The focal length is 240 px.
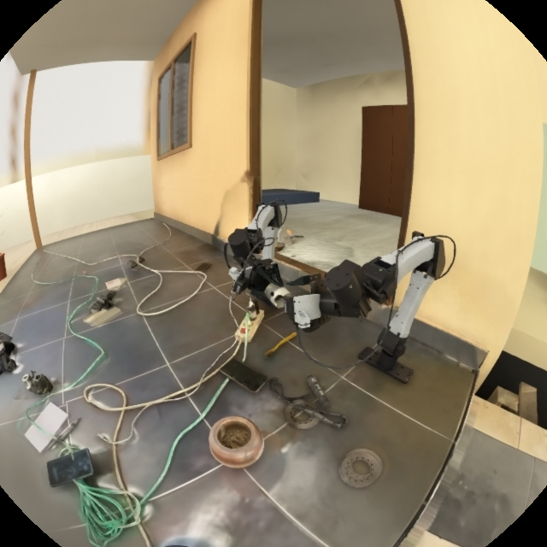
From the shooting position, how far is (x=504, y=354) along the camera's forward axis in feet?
3.32

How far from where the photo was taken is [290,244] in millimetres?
1698

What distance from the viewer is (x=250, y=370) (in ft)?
2.27

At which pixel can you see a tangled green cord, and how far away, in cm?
[118,492], 27.8 cm

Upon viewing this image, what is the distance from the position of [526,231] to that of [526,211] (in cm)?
6.2

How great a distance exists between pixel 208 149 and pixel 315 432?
187.3 centimetres

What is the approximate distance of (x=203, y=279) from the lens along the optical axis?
132.5 centimetres

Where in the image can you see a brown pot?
(249,444)

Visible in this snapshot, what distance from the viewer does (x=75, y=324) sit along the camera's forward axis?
0.84 m

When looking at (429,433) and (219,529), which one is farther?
(429,433)

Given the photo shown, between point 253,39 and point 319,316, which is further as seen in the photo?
point 253,39

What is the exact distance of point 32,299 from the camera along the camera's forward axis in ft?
3.27

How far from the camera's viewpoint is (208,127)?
1.57m

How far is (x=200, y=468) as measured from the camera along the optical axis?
39.7 centimetres

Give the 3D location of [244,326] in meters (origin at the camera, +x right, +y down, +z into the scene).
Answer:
(-0.112, 0.205, 0.910)

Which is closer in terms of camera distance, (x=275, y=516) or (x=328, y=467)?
(x=275, y=516)

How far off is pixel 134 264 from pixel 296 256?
1110mm

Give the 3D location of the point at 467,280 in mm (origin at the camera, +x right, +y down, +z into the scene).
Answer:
(677, 25, 637)

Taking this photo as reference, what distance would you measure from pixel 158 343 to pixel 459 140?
4.211 ft

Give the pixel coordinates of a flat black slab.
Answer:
(229, 370)
